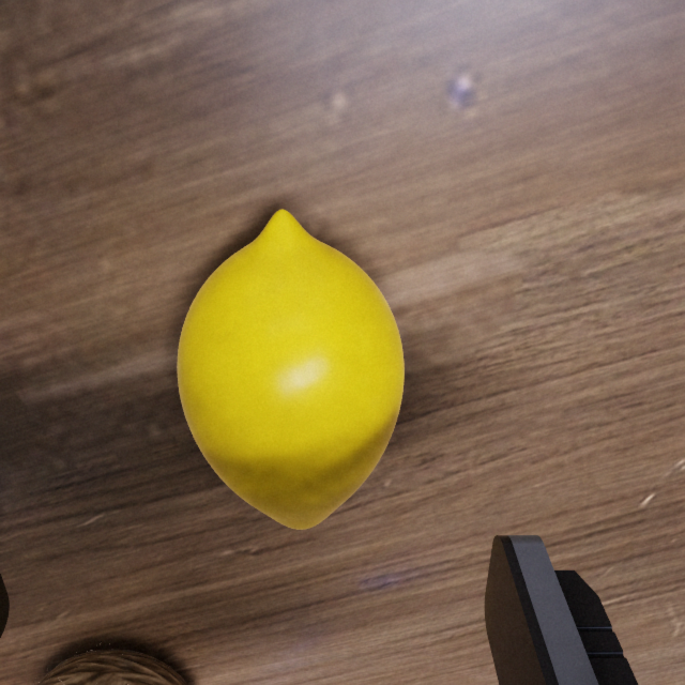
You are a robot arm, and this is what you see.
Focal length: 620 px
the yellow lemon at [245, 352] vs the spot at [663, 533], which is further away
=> the spot at [663, 533]
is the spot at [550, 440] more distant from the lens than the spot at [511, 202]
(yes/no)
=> yes
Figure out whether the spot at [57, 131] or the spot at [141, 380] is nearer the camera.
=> the spot at [57, 131]
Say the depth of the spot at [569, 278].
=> 18.6 cm
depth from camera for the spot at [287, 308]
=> 13.6 cm
